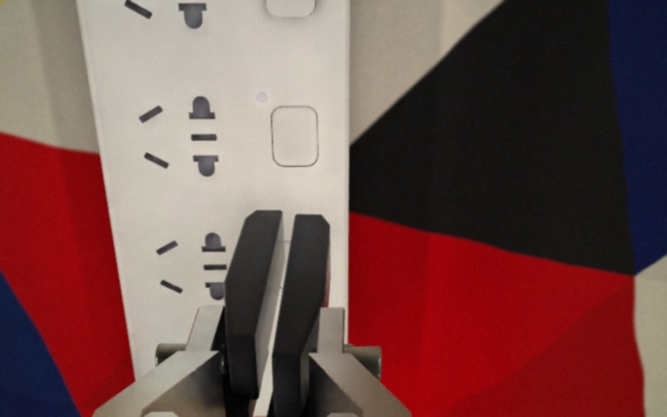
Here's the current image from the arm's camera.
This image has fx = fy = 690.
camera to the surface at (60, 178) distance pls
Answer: roughly 23.0 centimetres
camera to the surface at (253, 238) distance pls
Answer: roughly 16.4 centimetres
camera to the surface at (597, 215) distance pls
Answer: roughly 23.4 centimetres
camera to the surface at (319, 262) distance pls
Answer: roughly 15.5 centimetres
